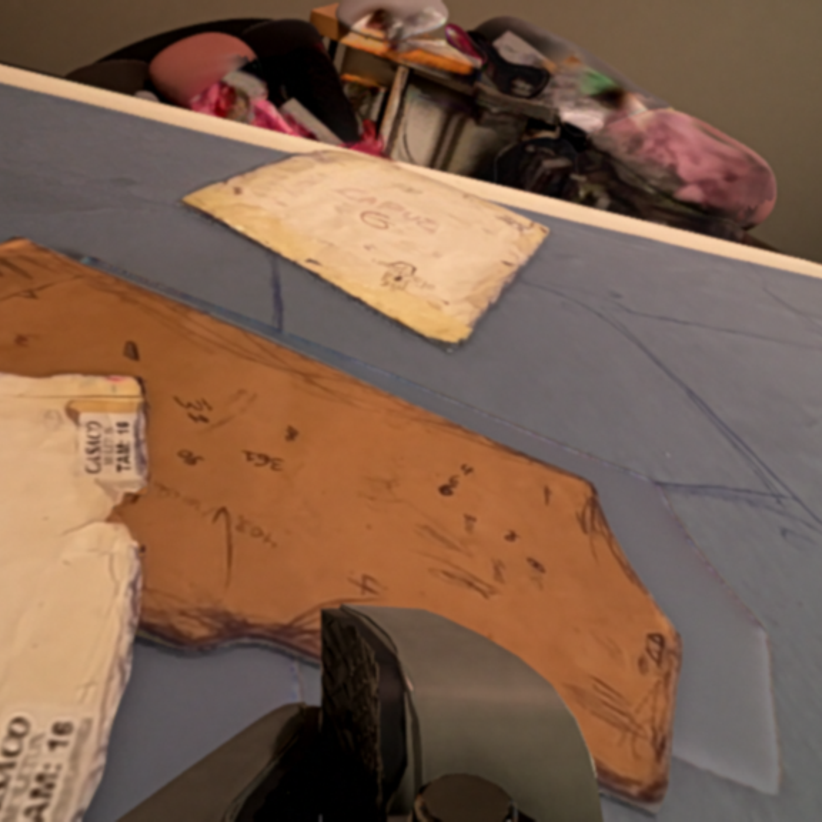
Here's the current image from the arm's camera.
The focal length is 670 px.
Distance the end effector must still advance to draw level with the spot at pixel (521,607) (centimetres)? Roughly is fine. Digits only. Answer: 14
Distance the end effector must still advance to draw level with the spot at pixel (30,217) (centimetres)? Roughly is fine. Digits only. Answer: 29
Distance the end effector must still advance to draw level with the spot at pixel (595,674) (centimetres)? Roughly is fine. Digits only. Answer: 12
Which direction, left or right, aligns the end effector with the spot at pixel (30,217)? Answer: left
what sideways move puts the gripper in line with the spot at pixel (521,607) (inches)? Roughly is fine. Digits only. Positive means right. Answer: +3
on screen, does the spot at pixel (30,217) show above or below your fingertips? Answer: above
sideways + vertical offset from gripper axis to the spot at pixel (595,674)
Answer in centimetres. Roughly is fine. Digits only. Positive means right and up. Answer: +9, -5
